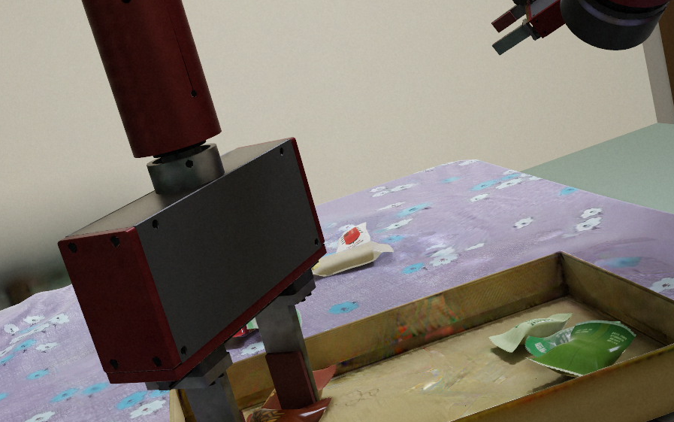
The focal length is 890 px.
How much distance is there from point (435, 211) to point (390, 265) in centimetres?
14.5

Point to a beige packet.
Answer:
(325, 264)

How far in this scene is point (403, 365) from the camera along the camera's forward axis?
0.632 metres

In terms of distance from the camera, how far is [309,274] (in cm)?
52.2

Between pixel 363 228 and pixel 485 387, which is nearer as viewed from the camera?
pixel 485 387

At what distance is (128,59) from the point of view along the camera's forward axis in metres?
0.428

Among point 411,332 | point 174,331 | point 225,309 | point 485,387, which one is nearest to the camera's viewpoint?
point 174,331

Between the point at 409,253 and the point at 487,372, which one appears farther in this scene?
the point at 409,253

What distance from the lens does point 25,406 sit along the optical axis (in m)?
0.778

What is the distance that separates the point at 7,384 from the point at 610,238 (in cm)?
57.0

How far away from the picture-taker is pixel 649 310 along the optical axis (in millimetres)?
553

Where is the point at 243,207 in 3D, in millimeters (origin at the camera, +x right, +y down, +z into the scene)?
(-49, -2, 467)

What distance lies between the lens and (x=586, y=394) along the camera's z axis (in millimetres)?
460

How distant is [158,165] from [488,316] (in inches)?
12.35

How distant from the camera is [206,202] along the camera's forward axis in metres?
0.439

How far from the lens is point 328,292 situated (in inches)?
33.32

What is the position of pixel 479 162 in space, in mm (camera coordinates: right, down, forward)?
(186, -63, 1162)

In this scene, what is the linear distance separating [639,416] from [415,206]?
0.578 m

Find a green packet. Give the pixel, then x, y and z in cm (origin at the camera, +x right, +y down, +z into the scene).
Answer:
(599, 349), at (15.6, 8.2, 52.5)
